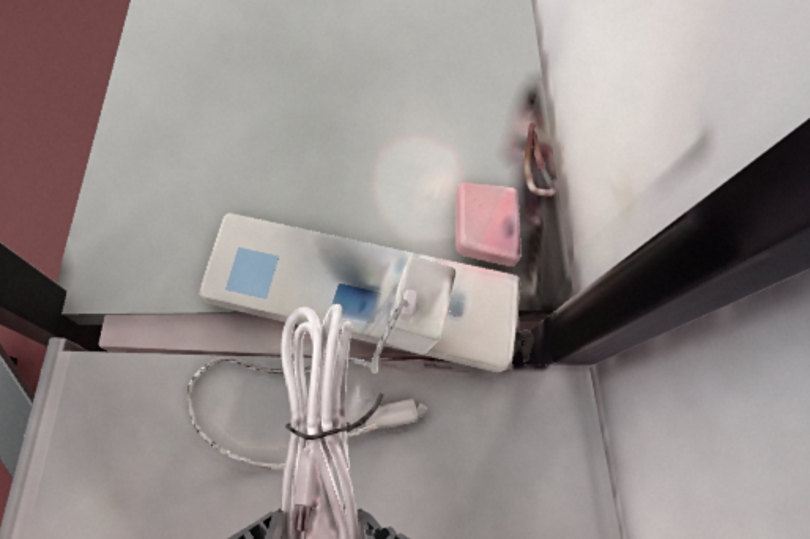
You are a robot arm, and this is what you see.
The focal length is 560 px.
the white cable at [408, 408] L/R of the fingertips = right
remaining gripper advance to the white cable at [408, 408] (metres) = 0.177
